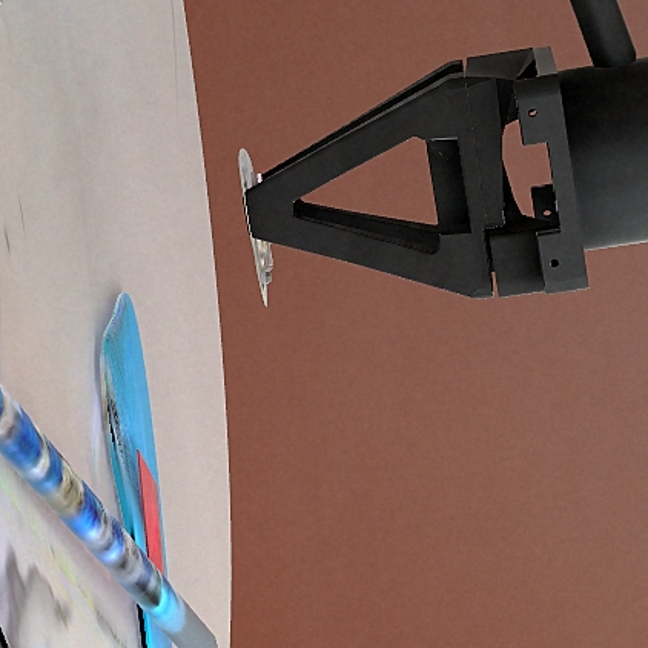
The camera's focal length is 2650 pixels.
The picture puts the point at (349, 175) at a depth of 2.43 metres.
From the lens, the point at (341, 642) is about 2.58 metres away.
distance from the point at (604, 645) to the point at (247, 343) is roughly 0.46 metres
